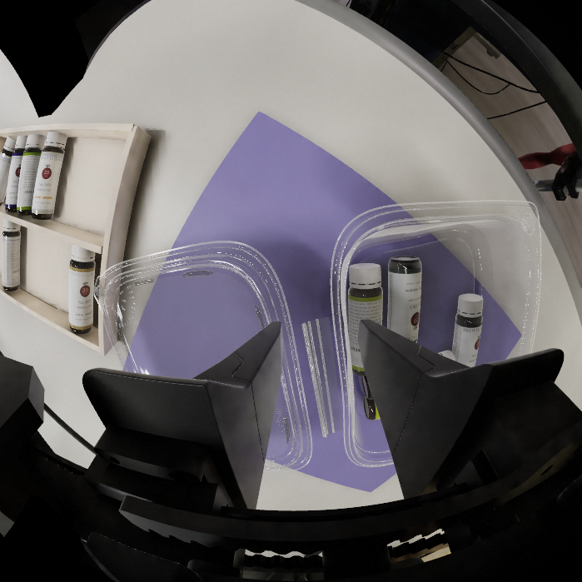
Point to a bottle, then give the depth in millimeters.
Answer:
(409, 295), 163 millimeters

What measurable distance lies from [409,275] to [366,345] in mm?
85

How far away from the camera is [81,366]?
21.4 centimetres

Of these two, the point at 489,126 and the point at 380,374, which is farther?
the point at 489,126

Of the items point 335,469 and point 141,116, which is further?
point 335,469

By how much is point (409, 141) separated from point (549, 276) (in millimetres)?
218

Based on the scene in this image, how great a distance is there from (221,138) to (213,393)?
0.18 metres

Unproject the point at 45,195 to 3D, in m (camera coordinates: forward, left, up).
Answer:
(0.147, 0.215, 0.082)

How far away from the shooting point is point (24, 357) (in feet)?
0.71

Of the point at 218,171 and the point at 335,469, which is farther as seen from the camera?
the point at 335,469

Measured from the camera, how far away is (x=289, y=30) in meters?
0.14

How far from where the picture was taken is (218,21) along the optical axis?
5.17 inches

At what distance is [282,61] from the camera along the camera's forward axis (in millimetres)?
146

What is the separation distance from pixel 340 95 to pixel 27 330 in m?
0.41

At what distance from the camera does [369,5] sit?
1.077ft

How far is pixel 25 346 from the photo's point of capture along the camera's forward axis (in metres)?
0.21

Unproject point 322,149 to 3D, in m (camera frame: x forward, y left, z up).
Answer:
(0.163, -0.022, 0.098)

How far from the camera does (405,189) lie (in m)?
0.17
